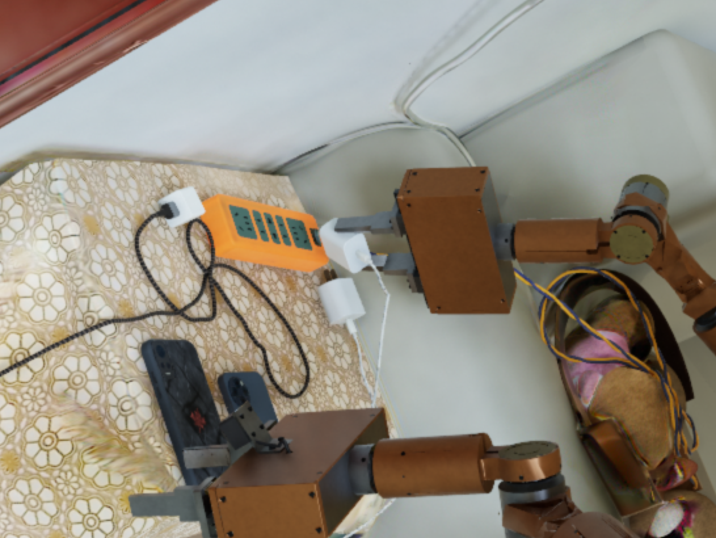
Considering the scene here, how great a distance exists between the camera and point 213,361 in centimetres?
156.4

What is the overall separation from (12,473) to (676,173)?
2.822 ft

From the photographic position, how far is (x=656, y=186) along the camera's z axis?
164.2cm

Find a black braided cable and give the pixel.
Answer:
(210, 277)

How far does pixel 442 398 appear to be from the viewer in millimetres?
1802

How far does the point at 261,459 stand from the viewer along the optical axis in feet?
4.093

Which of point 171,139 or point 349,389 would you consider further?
point 349,389

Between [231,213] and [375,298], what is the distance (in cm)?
24.1

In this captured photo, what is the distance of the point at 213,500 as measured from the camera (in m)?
1.208

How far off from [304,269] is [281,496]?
0.616 m

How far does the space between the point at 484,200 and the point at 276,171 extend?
0.361m

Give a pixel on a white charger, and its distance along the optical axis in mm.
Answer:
(353, 249), 1680 mm

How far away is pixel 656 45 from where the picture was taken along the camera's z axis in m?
1.941

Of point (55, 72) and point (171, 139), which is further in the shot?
point (171, 139)

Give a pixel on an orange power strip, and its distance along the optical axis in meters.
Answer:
(290, 244), 1.735 meters

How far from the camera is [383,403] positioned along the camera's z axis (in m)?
1.814

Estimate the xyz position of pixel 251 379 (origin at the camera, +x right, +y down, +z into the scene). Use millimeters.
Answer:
(-100, 104, 1590)

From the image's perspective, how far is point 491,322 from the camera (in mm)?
1833

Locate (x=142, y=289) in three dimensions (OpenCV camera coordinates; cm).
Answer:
(-19.1, 1.8, 151.4)

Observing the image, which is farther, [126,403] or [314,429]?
[126,403]
